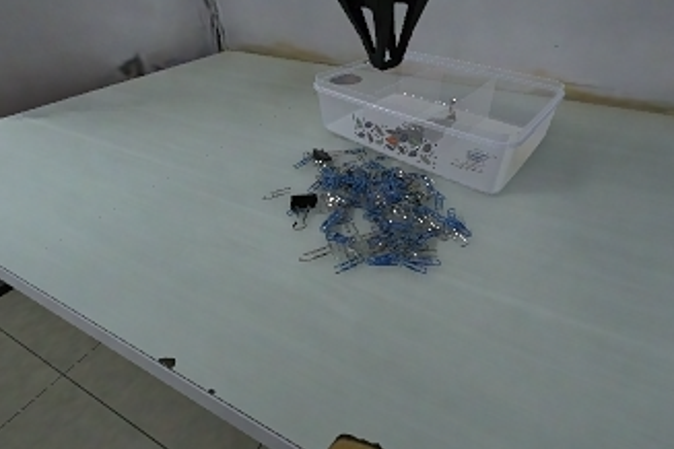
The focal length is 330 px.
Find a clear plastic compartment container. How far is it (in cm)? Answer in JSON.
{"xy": [475, 153], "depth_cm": 33.4}
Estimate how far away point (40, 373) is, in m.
0.907
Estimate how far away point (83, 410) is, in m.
0.836
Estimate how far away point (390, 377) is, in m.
0.203
